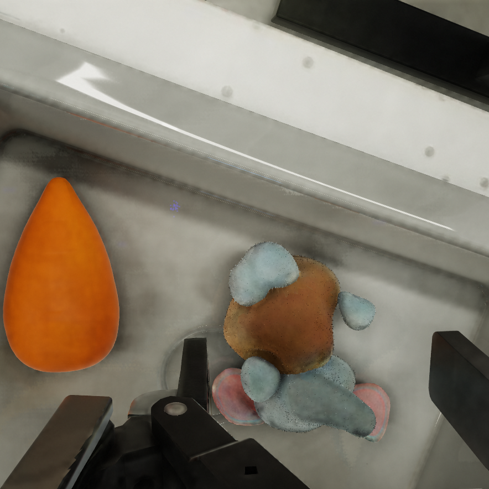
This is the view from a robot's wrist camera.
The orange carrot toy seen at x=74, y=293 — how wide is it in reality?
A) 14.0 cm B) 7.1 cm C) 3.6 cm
C
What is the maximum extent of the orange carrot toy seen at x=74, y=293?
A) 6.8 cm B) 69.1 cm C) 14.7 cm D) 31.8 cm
A
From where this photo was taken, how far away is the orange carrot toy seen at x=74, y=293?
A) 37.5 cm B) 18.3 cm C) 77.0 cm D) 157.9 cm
B
